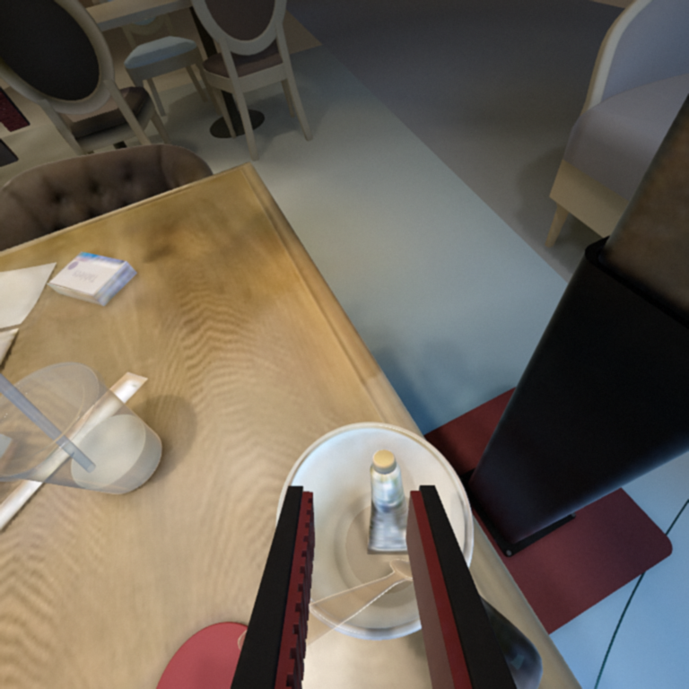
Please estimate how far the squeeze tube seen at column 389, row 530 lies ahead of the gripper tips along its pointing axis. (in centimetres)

~8.9 centimetres

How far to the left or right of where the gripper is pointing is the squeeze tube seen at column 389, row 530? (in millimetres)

right 25 millimetres

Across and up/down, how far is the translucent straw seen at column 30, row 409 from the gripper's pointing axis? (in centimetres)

left 22.5 centimetres, down 4.5 centimetres

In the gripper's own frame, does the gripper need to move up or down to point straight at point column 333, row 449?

down

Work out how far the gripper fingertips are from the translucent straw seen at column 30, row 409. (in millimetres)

~263 millimetres

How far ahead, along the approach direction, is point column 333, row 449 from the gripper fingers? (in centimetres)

~8.0 centimetres

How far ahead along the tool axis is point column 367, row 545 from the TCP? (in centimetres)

~10.5 centimetres

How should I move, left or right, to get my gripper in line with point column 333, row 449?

left

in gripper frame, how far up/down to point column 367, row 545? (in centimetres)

down 14.8 centimetres

